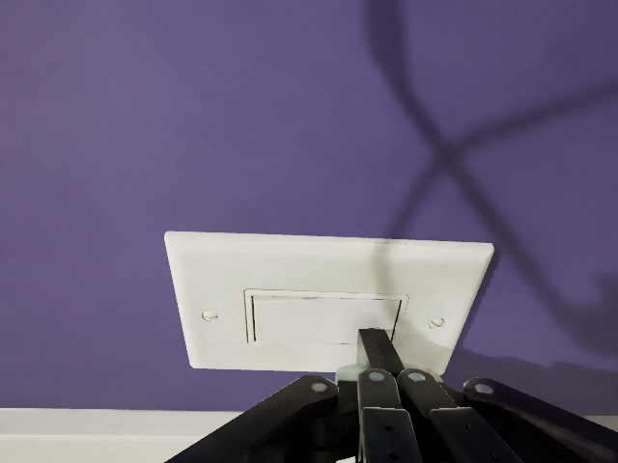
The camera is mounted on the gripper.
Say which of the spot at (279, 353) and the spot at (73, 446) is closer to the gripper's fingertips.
The spot at (279, 353).
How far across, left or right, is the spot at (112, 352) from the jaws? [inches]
4.7 inches to the left.
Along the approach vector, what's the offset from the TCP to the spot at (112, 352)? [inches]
0.9 inches.
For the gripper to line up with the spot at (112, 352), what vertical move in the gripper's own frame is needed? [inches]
0.4 inches down.
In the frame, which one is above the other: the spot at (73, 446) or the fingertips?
The fingertips.
